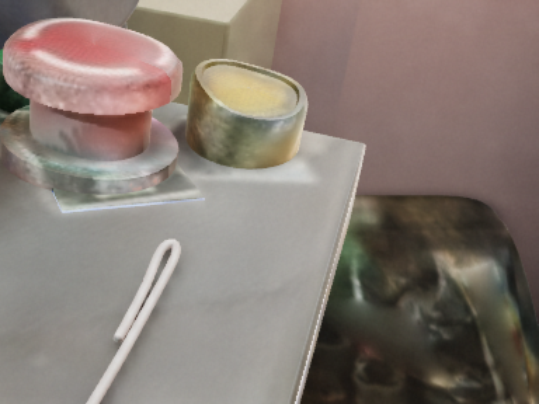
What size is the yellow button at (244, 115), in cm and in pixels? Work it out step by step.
Actual span: about 2.9 cm
Edge pixels: (188, 104), (303, 128)
Span in pixels = sqrt((303 - 188)^2 + (128 - 104)^2) = 117 px
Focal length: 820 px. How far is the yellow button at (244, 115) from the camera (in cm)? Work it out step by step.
Depth = focal length * actual span / span in pixels = 820 * 2.9 / 117 = 20.3 cm
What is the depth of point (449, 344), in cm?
119.3
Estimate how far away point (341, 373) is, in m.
1.148
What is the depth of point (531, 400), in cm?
117.8
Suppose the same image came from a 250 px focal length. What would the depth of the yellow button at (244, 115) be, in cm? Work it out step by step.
Depth = focal length * actual span / span in pixels = 250 * 2.9 / 117 = 6.2 cm
